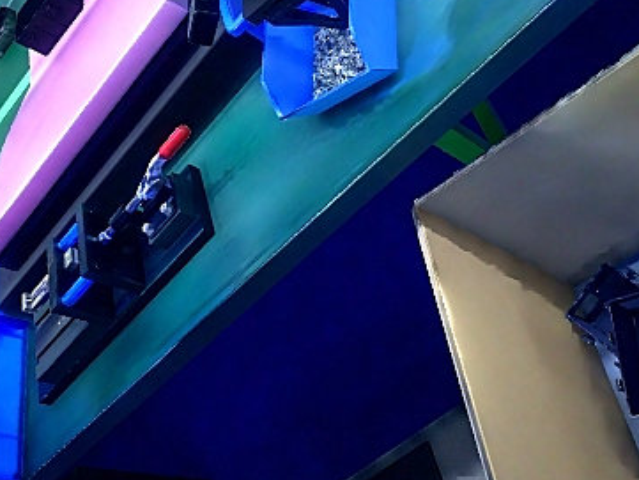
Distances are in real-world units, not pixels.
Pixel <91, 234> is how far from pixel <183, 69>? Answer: ~21.0 centimetres.
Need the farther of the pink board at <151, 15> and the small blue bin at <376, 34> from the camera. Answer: The pink board.
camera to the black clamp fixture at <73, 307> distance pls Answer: ~85.4 centimetres.
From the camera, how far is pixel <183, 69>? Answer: ~85.3 centimetres.
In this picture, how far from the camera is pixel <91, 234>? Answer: ~85.0 centimetres.
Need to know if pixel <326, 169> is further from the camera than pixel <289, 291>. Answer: No.
